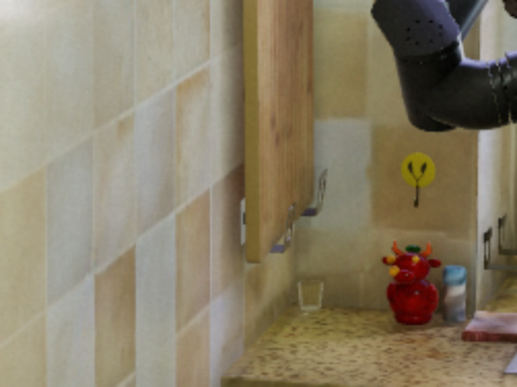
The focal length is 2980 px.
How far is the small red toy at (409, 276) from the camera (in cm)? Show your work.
Real span: about 10.4 cm
Endpoints: (407, 324), (411, 245)
Span in pixels = sqrt((411 - 407)^2 + (324 - 245)^2) = 79 px
Distance = focal length * real span / span in pixels = 2980 * 10.4 / 79 = 392.3 cm
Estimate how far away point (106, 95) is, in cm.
314.3
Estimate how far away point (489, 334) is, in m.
3.84
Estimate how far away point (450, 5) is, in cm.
337.1
